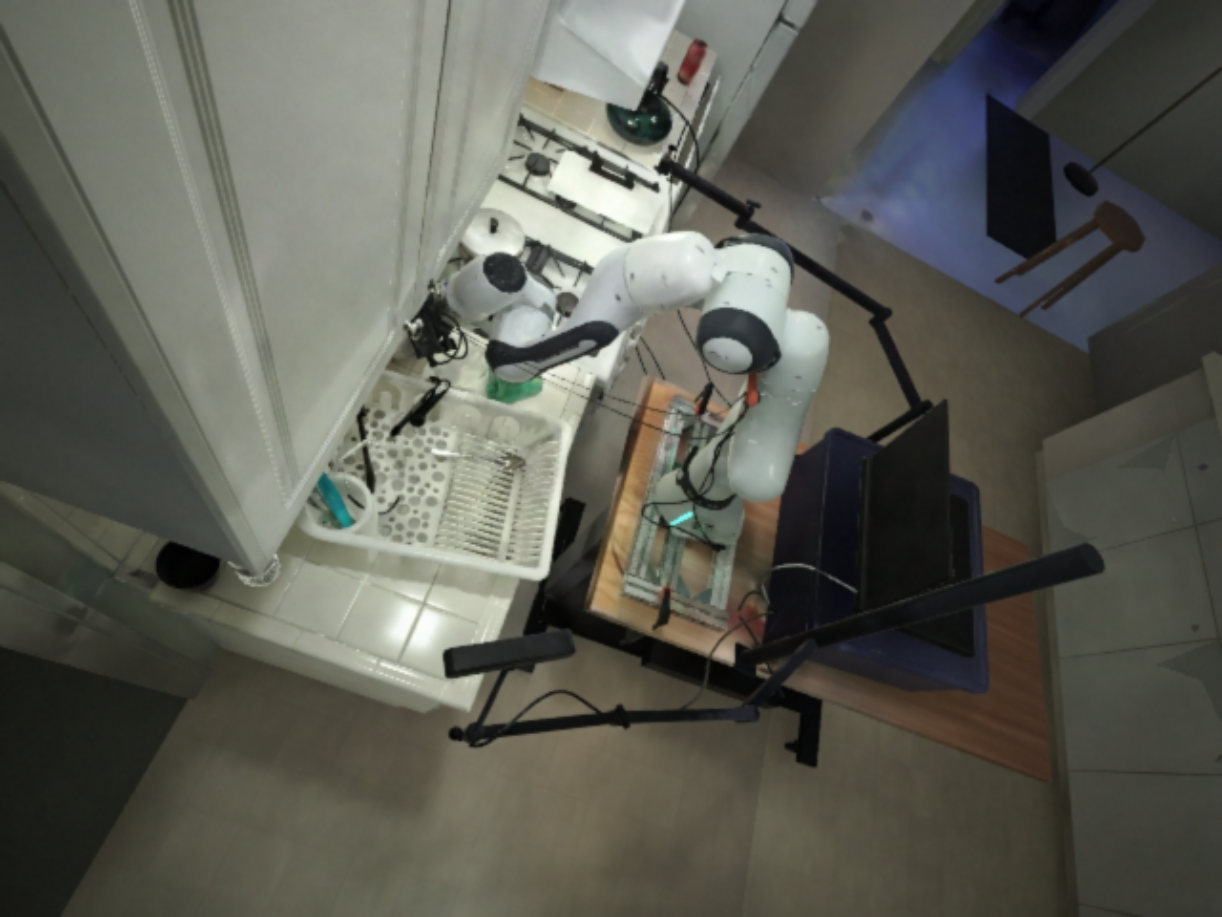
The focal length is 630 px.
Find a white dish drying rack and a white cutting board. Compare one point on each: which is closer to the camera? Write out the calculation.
White dish drying rack: pixel (470, 478), depth ≈ 124.5 cm
White cutting board: pixel (600, 184), depth ≈ 171.5 cm
Compare the depths: 124.5 < 171.5
Closer: white dish drying rack
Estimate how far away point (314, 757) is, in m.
1.77
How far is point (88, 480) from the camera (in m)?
0.53
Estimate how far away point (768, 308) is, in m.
0.83
